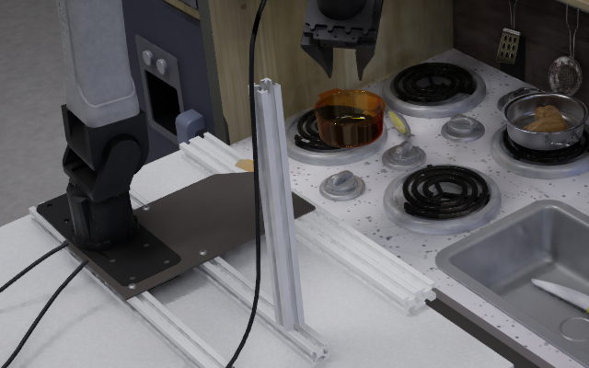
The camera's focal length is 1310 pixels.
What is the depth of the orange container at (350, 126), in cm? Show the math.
True span ≈ 8.1 cm
Opposite edges: (316, 116), (383, 120)
Span in the image = √((383 - 316)² + (120 - 116)²) = 67 px
Distance from the camera = focal length × true span / span in the image = 1310 × 8.1 / 67 = 158.4 cm
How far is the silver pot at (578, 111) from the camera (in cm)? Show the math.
True span ≈ 9.6 cm
Opposite edges: (502, 112), (583, 128)
Span in the image = √((583 - 502)² + (128 - 112)²) = 83 px
Distance from the camera = focal length × true span / span in the image = 1310 × 9.6 / 83 = 151.5 cm
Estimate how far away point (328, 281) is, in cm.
130.1
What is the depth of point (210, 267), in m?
1.303
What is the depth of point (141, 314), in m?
1.272
